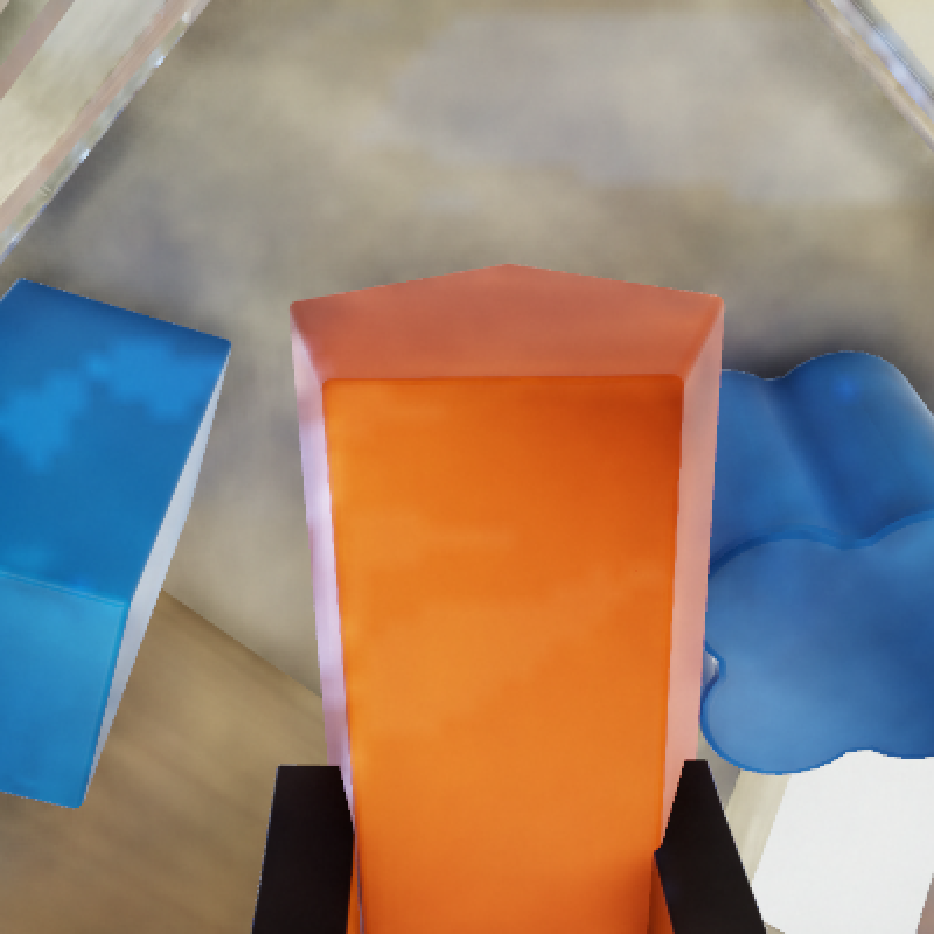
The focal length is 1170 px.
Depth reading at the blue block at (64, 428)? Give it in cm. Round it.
13
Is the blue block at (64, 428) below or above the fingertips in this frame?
above
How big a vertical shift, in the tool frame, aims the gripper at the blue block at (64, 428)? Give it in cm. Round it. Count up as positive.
+4
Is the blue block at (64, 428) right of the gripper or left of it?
left
